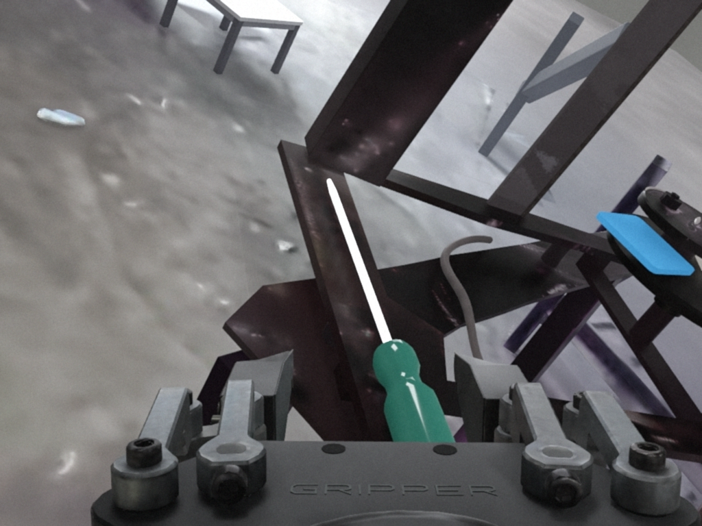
how far between the green handled screwdriver located at (417, 413) and the white table located at (236, 11)
In centimetres, please.
=> 171.2
If I'm looking through this camera, how far away is the bluish white scrap located at (66, 117) (centimetres)?
=> 143.8
Can you tell me whether the point at (279, 514) or the blue rectangular block located at (659, 252) is closer to the camera?
=> point at (279, 514)
What's the distance from my viewpoint to the point at (513, 199) (centimetres)?
=> 53.5
